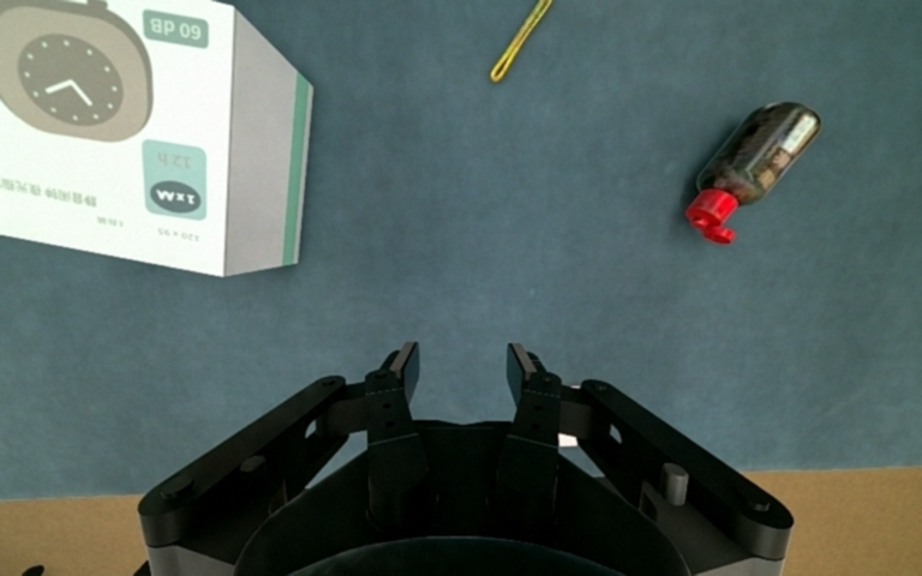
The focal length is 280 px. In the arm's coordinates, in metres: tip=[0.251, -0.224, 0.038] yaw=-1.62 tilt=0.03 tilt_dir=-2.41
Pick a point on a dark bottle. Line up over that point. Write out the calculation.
Dark bottle: at (737, 178)
Spot straight below the gripper: (461, 302)
Error right in the picture ≈ 0.222 m
Error up in the picture ≈ 0.116 m
Picture right, in the arm's axes = (cos(yaw), sin(yaw)) = (cos(-1.62), sin(-1.62)) = (-0.049, -0.999)
Picture up, in the arm's axes = (-sin(yaw), cos(yaw)) = (0.999, -0.049)
Move = error right × picture right + error up × picture up = 0.222 × (-0.049, -0.999) + 0.116 × (0.999, -0.049) = (0.105, -0.227) m
New position = tip + move = (0.251, -0.224) + (0.105, -0.227) = (0.356, -0.451) m
Distance to move = √(0.105² + (-0.227)²) = 0.250 m
Lined up before the move (within 0.02 m)? 0.250 ≥ 0.02, so no
